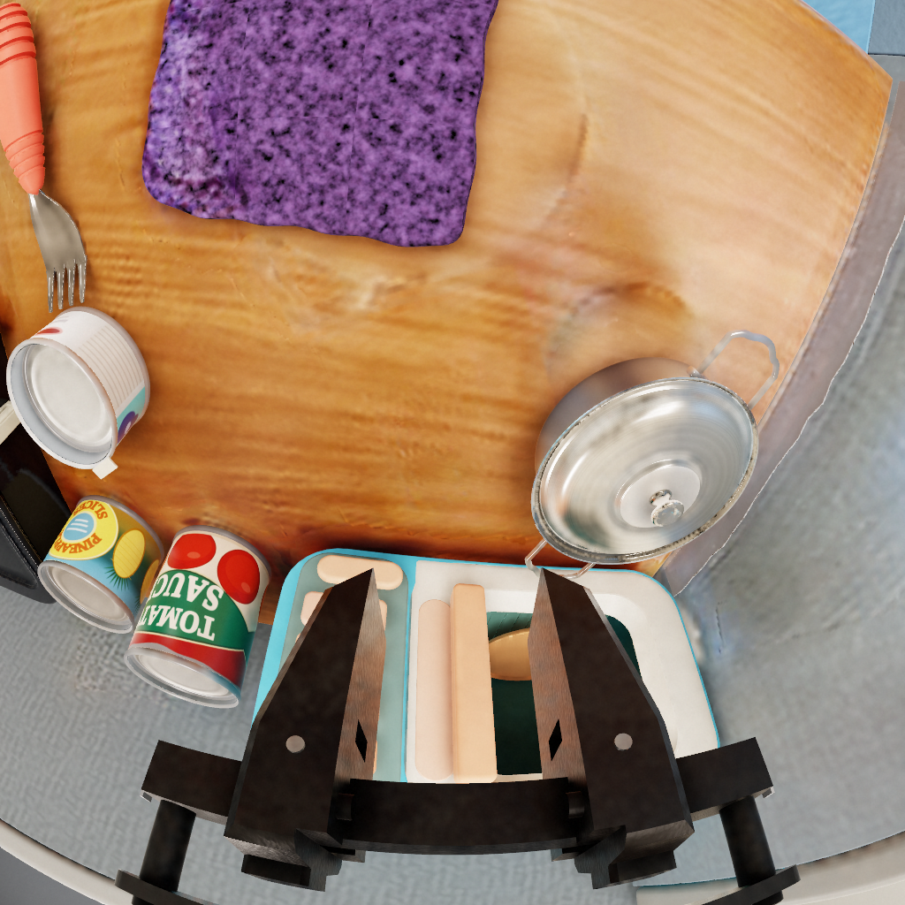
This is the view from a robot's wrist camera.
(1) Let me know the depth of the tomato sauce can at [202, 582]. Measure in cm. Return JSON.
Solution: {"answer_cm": 20.0}
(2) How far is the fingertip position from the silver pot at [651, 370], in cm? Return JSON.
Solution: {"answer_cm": 11.6}
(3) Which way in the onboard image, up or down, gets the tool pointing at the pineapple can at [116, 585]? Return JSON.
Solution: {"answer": "down"}
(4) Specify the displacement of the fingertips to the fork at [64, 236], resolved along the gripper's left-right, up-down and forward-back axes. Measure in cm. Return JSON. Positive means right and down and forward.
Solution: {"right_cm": -15.8, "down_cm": -8.8, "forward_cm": 8.7}
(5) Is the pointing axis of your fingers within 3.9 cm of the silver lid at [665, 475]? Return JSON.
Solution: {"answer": false}
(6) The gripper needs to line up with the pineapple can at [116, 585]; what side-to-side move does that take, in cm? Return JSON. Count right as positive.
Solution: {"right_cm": -18.4}
